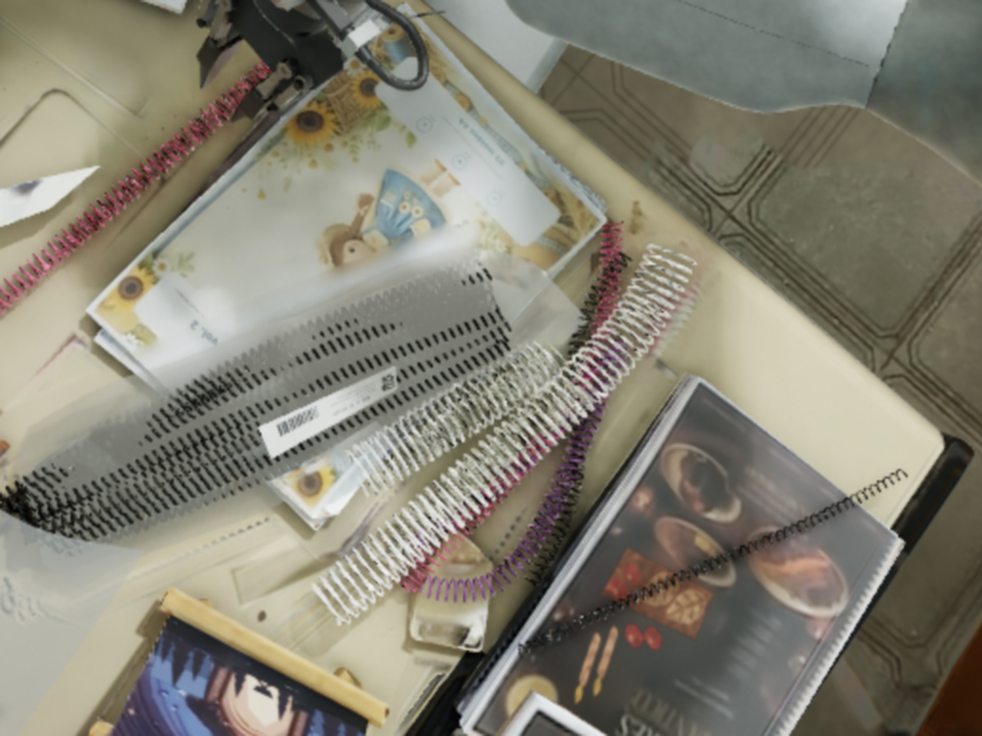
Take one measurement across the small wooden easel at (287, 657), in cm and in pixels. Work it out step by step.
True size ~ 17.0 cm
Edges: (166, 592), (388, 712)
Apparent size = sqrt((388 - 166)**2 + (712 - 592)**2) = 252 px
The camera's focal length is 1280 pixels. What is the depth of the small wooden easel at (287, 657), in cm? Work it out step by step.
Distance = focal length * true size / apparent size = 1280 * 17.0 / 252 = 86.3 cm
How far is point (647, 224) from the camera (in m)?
0.953
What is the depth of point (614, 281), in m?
0.930
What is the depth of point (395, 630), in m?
0.909
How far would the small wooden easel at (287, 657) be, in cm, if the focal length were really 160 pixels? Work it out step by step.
Distance = focal length * true size / apparent size = 160 * 17.0 / 252 = 10.8 cm
